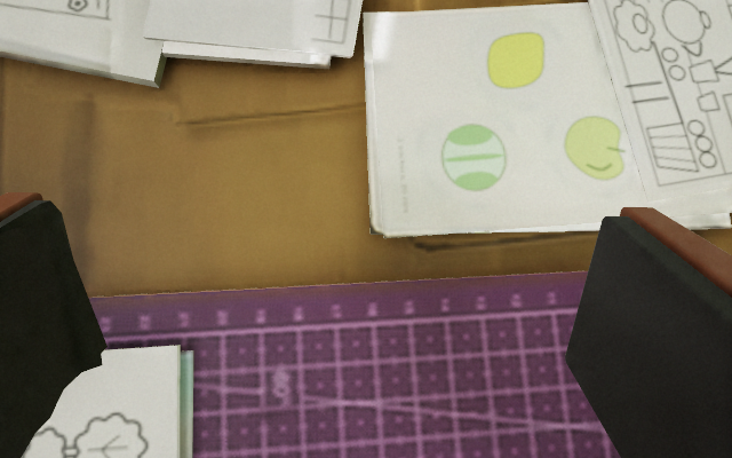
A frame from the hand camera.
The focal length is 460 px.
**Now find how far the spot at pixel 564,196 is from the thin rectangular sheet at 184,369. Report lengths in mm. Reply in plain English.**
About 116 mm, straight-line.

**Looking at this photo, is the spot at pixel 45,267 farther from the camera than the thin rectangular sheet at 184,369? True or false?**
false

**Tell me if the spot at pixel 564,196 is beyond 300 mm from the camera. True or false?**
false

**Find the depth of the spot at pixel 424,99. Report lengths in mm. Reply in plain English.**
Maybe 139 mm.

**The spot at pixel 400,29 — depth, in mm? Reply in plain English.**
Close to 143 mm.

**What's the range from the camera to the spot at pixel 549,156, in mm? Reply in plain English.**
That's 138 mm.

